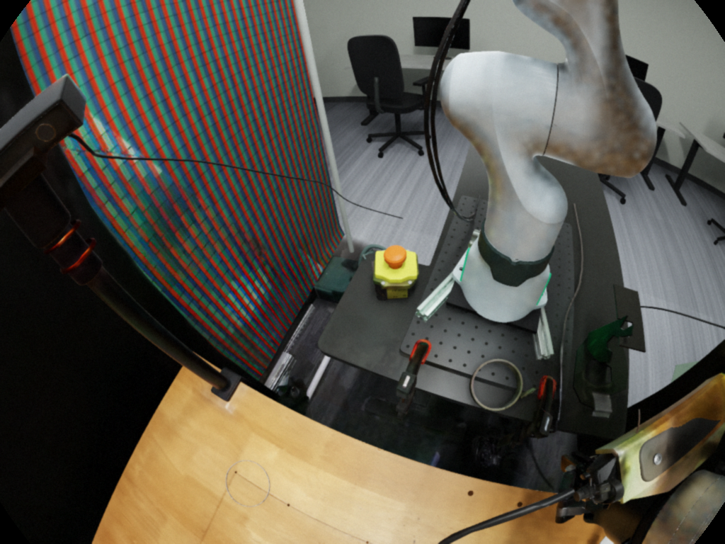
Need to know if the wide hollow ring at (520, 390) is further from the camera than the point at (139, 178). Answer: Nope
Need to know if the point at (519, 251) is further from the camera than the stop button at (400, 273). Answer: Nope
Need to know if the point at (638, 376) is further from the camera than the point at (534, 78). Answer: Yep
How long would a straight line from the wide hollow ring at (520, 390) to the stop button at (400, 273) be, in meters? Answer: About 0.286m
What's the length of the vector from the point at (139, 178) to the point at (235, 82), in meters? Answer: About 0.412m
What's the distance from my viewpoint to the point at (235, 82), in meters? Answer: About 0.701m
